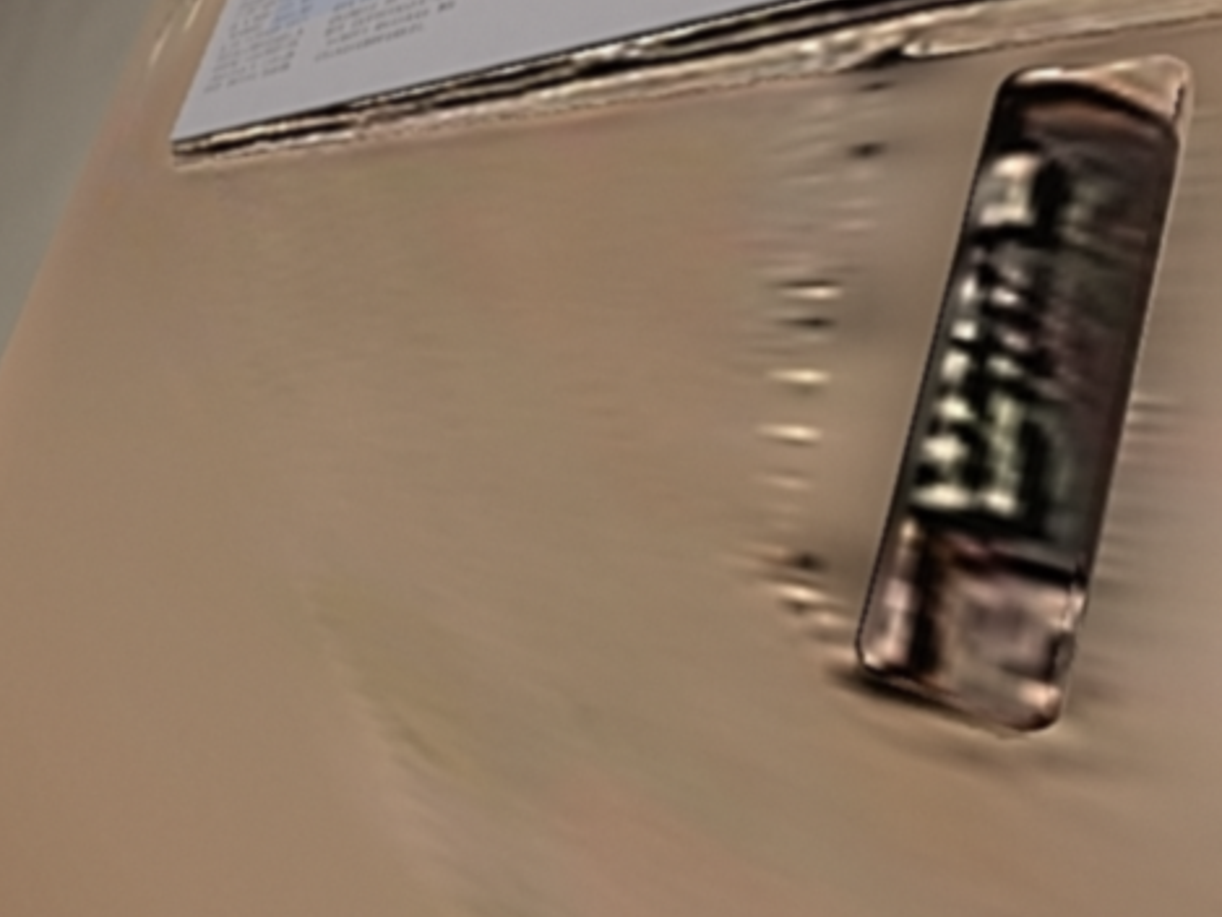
Q: What's the span of the small dark rod along its longest direction?
(1) 70.5 cm (2) 16.3 cm (3) 33.9 cm (4) 7.8 cm
A: 4
Q: How far does the camera sit from the small dark rod?
(1) 5.7 cm (2) 3.6 cm (3) 14.6 cm (4) 9.1 cm
A: 4
